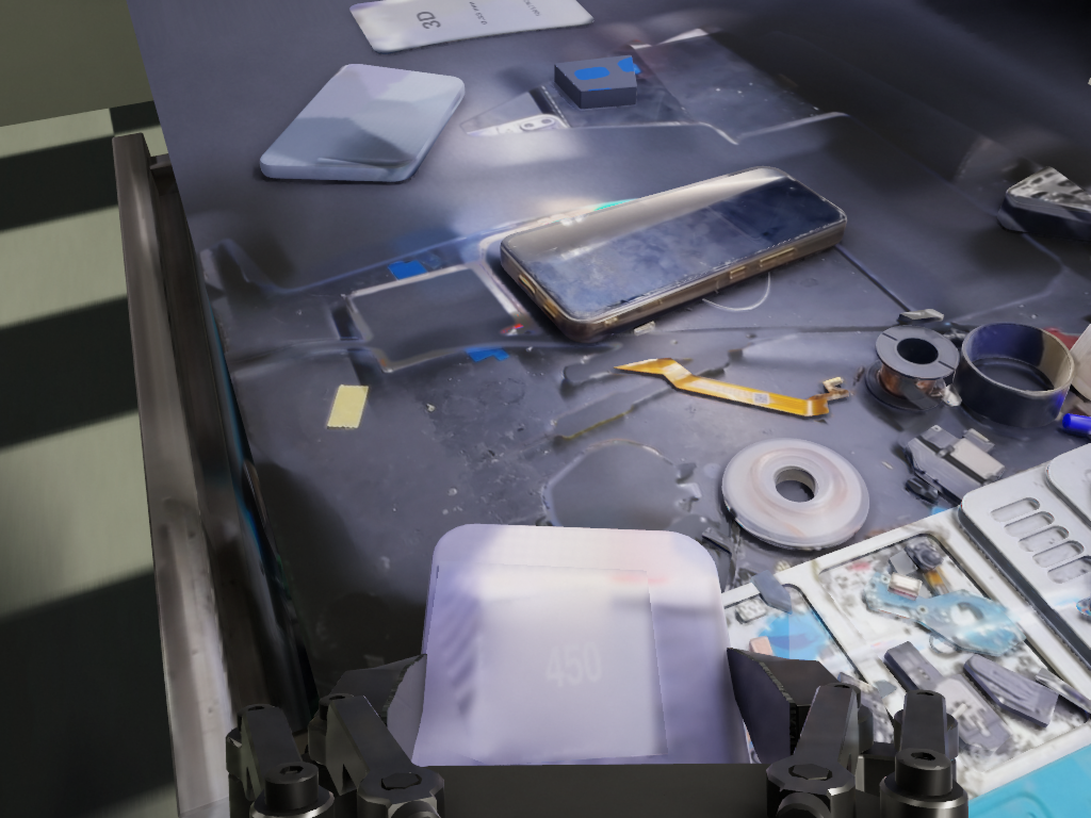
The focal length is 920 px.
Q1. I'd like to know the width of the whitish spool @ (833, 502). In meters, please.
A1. About 0.053 meters across.

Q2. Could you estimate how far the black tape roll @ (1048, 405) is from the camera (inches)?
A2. The black tape roll @ (1048, 405) sits about 14.2 inches away.

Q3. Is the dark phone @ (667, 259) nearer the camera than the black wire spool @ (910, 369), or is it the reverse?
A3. Going with the black wire spool.

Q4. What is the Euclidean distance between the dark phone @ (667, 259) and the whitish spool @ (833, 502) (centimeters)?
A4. 15.0 centimeters or so.

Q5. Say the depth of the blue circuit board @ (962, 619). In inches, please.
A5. The camera is 11.6 inches from the blue circuit board @ (962, 619).

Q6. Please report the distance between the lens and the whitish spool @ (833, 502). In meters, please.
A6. It's about 0.334 meters away.

